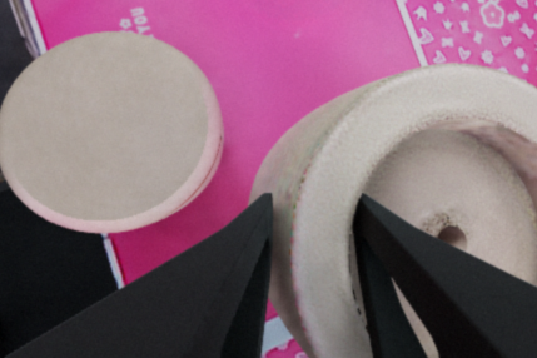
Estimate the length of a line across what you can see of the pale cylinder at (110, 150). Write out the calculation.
Physical size: about 13.5 cm
Edges: (110, 31), (110, 232)
Size in pixels = 232 - 31 = 201 px
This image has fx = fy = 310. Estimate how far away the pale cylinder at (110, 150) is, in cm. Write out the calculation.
Distance = focal length * physical size / size in pixels = 310 * 13.5 / 201 = 20.8 cm
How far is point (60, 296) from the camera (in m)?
0.652
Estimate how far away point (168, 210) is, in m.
0.212
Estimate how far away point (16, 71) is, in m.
0.906
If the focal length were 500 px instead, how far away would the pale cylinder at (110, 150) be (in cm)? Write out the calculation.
Distance = focal length * physical size / size in pixels = 500 * 13.5 / 201 = 33.6 cm
